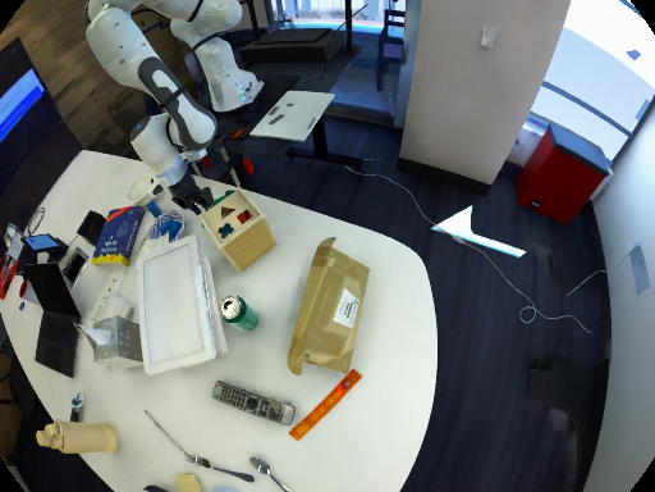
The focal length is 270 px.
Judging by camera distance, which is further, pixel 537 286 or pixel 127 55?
pixel 537 286

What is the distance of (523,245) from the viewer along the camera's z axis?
4.960 feet

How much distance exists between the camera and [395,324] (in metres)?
0.625

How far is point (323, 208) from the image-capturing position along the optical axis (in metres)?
1.753

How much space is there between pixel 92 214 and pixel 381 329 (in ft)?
3.855

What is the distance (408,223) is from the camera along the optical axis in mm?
1652

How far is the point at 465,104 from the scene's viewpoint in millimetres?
1232

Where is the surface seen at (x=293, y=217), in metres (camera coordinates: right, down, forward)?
(-0.102, -0.087, 0.804)

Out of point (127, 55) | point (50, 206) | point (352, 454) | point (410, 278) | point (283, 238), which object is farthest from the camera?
point (50, 206)

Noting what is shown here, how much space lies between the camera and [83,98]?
127.3 cm

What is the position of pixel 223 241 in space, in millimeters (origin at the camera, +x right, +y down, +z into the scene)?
(-255, -11, 623)

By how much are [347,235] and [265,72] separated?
36.15 inches

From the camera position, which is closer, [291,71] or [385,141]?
[291,71]

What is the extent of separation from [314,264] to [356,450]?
44.7 centimetres

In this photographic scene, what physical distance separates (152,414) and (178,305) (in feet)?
1.132

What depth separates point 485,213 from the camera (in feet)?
5.437

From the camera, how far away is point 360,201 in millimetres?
1760
